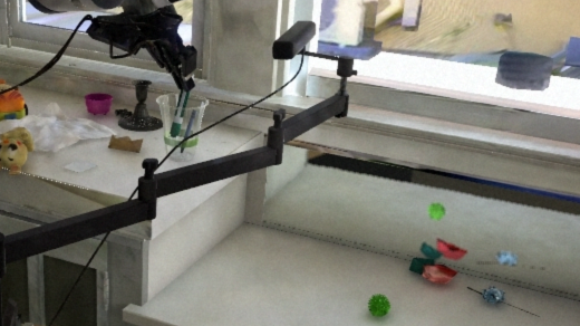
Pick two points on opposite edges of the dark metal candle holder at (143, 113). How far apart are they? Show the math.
True span: about 10.7 cm
Edges: (140, 80), (140, 131)
Apparent span = 131 - 80 = 51 px
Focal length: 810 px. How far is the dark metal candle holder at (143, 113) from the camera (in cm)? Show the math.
Depth = focal length * true span / apparent span = 810 * 10.7 / 51 = 169.9 cm
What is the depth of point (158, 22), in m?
1.346
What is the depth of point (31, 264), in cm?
148.6
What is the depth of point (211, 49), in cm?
168.0
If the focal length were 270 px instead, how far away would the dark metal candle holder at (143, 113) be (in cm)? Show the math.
Depth = focal length * true span / apparent span = 270 * 10.7 / 51 = 56.6 cm
